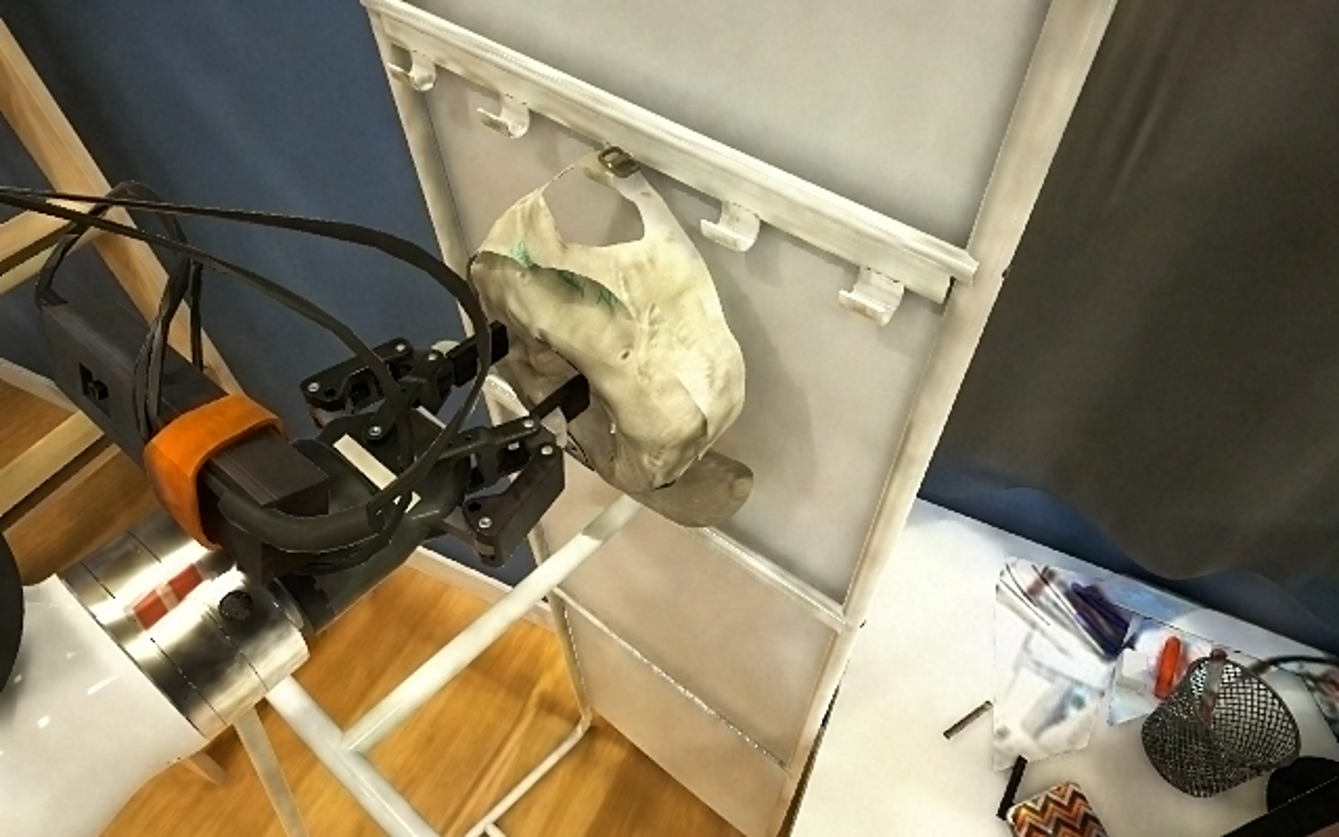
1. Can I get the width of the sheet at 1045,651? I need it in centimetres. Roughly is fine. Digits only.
13
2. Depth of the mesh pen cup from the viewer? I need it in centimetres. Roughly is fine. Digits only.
80
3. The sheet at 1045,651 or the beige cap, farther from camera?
sheet
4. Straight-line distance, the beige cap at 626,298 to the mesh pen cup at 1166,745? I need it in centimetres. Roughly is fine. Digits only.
76
